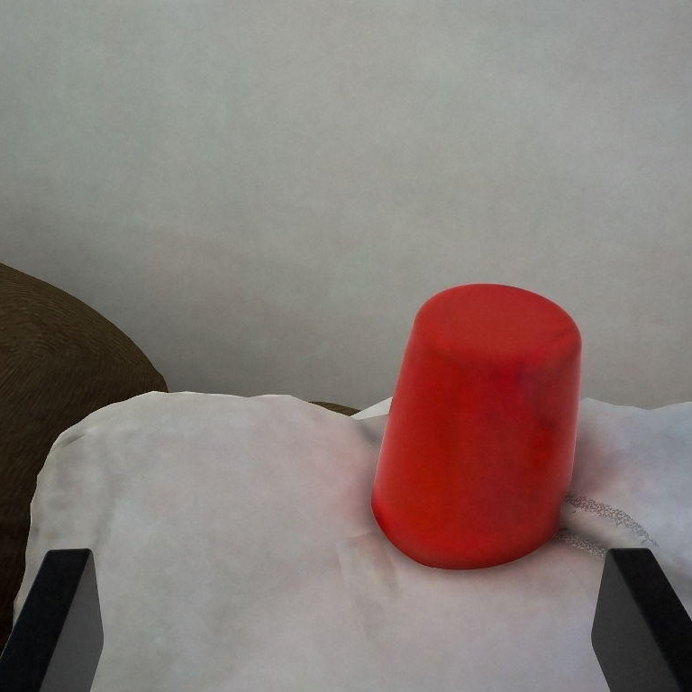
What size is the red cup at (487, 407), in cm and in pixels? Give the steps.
True size ≈ 10.1 cm
Opposite edges: (453, 570), (513, 286)
Size in pixels = sqrt((513 - 453)^2 + (570 - 286)^2) = 290 px
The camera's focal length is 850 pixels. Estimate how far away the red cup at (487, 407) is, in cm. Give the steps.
Distance = focal length * true size / size in pixels = 850 * 10.1 / 290 = 29.6 cm
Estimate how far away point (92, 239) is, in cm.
66.4
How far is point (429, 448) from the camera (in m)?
0.282
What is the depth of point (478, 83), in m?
0.503
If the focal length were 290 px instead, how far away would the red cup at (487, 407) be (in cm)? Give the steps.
Distance = focal length * true size / size in pixels = 290 * 10.1 / 290 = 10.1 cm
